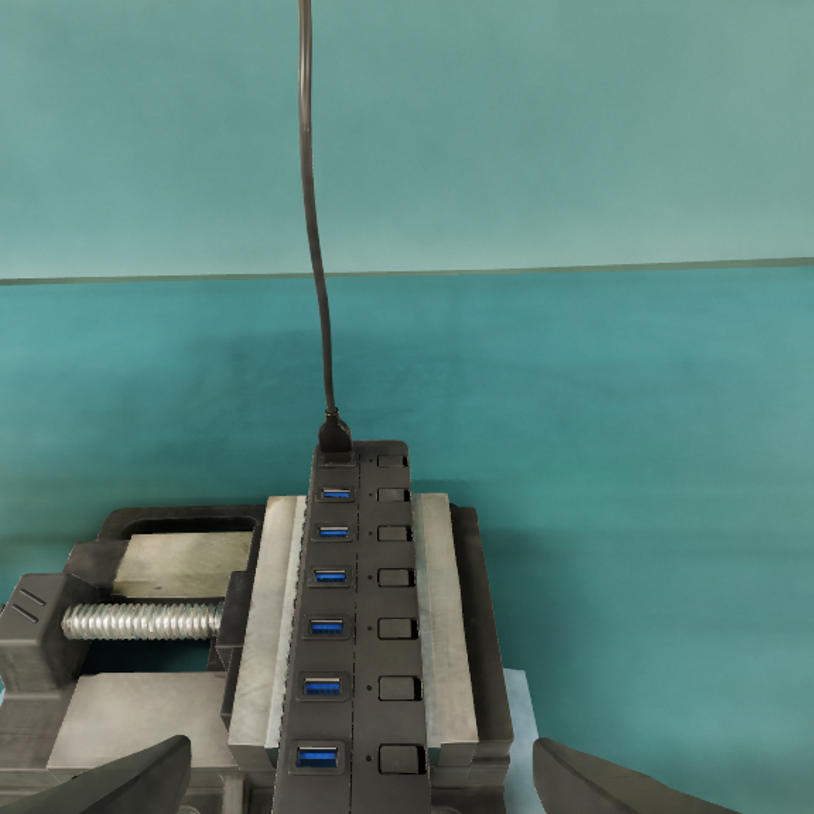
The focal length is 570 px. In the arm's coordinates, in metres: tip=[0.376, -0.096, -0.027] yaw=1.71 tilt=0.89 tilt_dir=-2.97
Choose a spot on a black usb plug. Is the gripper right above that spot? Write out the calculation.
Black usb plug: at (331, 444)
Where the gripper would land: (368, 812)
Gap right in the picture: about -0.015 m
Gap up in the picture: about 0.134 m
Picture right, in the arm's axes = (cos(yaw), sin(yaw)) = (cos(1.71), sin(1.71)) = (-0.139, 0.990)
Picture up, in the arm's axes = (-sin(yaw), cos(yaw)) = (-0.990, -0.139)
Move = gap right * picture right + gap up * picture up = -0.015 * (-0.139, 0.990) + 0.134 * (-0.990, -0.139) = (-0.131, -0.033) m
Goal = tip + move = (0.376, -0.096) + (-0.131, -0.033) = (0.245, -0.129) m
Length of the move = sqrt((-0.131)^2 + (-0.033)^2) = 0.135 m
Lined up (within 0.02 m)? 0.135 >= 0.02, so no
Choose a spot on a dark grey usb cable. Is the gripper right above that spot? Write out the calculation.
Dark grey usb cable: at (307, 31)
Where the gripper would land: (368, 812)
Gap right in the picture: about -0.011 m
Gap up in the picture: about 0.146 m
Picture right, in the arm's axes = (cos(yaw), sin(yaw)) = (cos(1.71), sin(1.71)) = (-0.139, 0.990)
Picture up, in the arm's axes = (-sin(yaw), cos(yaw)) = (-0.990, -0.139)
Move = gap right * picture right + gap up * picture up = -0.011 * (-0.139, 0.990) + 0.146 * (-0.990, -0.139) = (-0.143, -0.031) m
Goal = tip + move = (0.376, -0.096) + (-0.143, -0.031) = (0.233, -0.127) m
Length of the move = sqrt((-0.143)^2 + (-0.031)^2) = 0.146 m
Lined up (within 0.02 m)? 0.146 >= 0.02, so no
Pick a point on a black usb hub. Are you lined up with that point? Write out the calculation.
Black usb hub: at (348, 611)
Where the gripper would land: (368, 812)
Gap right in the picture: about -0.007 m
Gap up in the picture: about 0.063 m
Picture right, in the arm's axes = (cos(yaw), sin(yaw)) = (cos(1.71), sin(1.71)) = (-0.139, 0.990)
Picture up, in the arm's axes = (-sin(yaw), cos(yaw)) = (-0.990, -0.139)
Move = gap right * picture right + gap up * picture up = -0.007 * (-0.139, 0.990) + 0.063 * (-0.990, -0.139) = (-0.061, -0.016) m
Goal = tip + move = (0.376, -0.096) + (-0.061, -0.016) = (0.315, -0.112) m
Length of the move = sqrt((-0.061)^2 + (-0.016)^2) = 0.063 m
Lined up (within 0.02 m)? 0.063 >= 0.02, so no
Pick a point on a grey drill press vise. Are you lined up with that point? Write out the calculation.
Grey drill press vise: at (28, 727)
Where the gripper would land: (368, 812)
Gap right in the picture: about -0.128 m
Gap up in the picture: about 0.035 m
Picture right, in the arm's axes = (cos(yaw), sin(yaw)) = (cos(1.71), sin(1.71)) = (-0.139, 0.990)
Picture up, in the arm's axes = (-sin(yaw), cos(yaw)) = (-0.990, -0.139)
Move = gap right * picture right + gap up * picture up = -0.128 * (-0.139, 0.990) + 0.035 * (-0.990, -0.139) = (-0.017, -0.132) m
Goal = tip + move = (0.376, -0.096) + (-0.017, -0.132) = (0.359, -0.228) m
Length of the move = sqrt((-0.017)^2 + (-0.132)^2) = 0.133 m
Lined up (within 0.02 m)? 0.133 >= 0.02, so no
